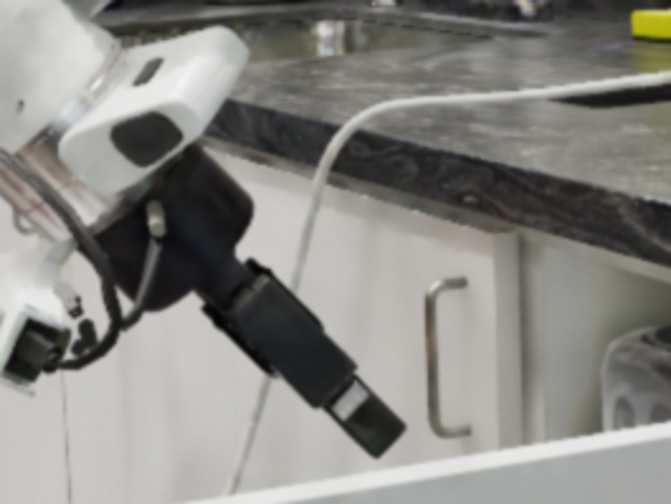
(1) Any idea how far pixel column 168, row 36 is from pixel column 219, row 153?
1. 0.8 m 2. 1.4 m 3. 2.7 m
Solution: 1. 0.8 m
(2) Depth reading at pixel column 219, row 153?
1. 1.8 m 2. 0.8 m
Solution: 1. 1.8 m
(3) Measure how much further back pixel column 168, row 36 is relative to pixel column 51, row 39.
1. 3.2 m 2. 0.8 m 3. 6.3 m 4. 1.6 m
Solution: 4. 1.6 m
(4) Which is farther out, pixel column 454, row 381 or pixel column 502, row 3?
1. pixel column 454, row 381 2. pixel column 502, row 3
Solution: 2. pixel column 502, row 3
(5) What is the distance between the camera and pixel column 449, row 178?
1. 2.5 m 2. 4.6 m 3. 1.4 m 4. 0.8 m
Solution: 3. 1.4 m
